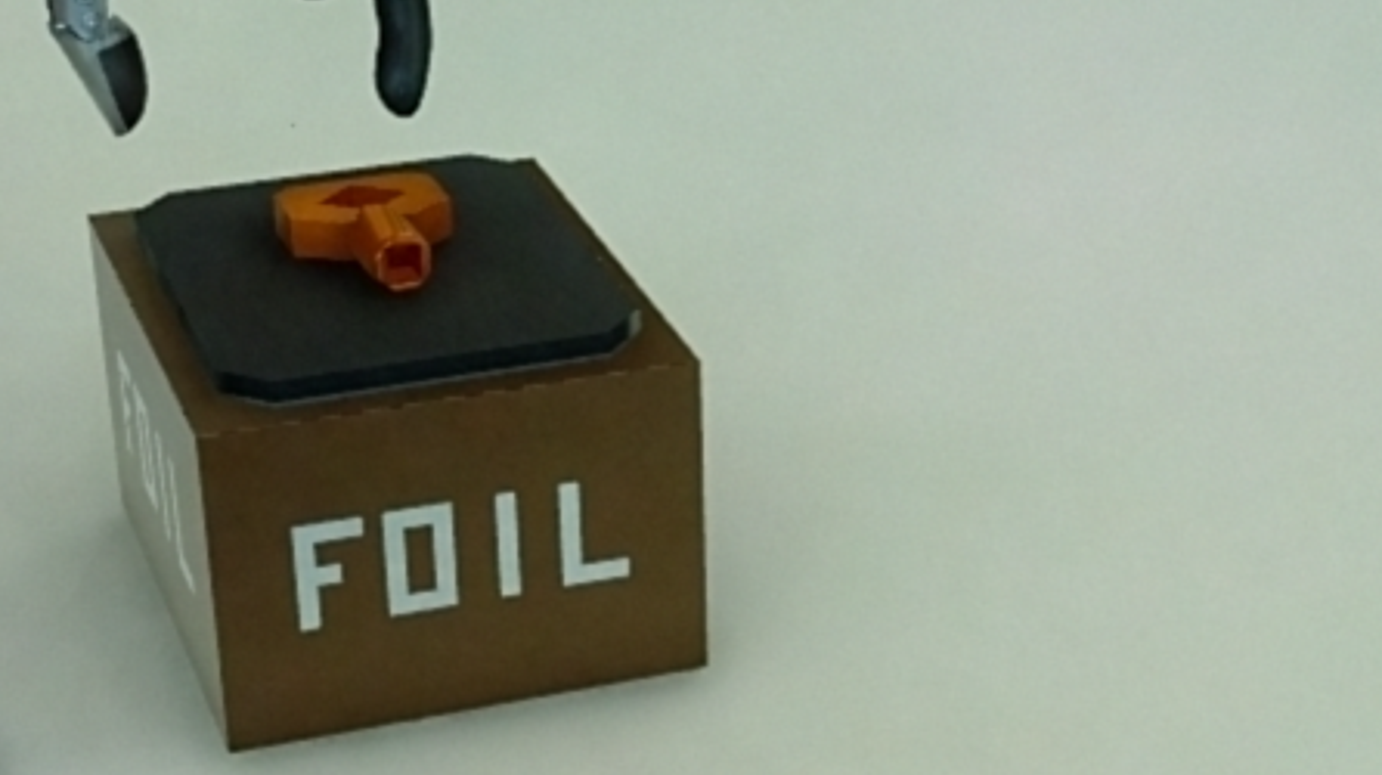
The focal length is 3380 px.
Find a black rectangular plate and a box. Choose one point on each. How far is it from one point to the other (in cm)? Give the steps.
Black rectangular plate: at (233, 277), depth ≈ 73.9 cm
Box: at (299, 522), depth ≈ 70.1 cm
Difference in the image plane ≈ 6.0 cm
Depth difference = 73.9 − 70.1 = 3.8 cm
Straight-line distance = √(difference in the image plane² + depth difference²) = √(6.0² + 3.8²) = 7.1 cm
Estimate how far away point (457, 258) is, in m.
0.75
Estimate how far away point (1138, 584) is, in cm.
79.4
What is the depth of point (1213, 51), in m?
1.12
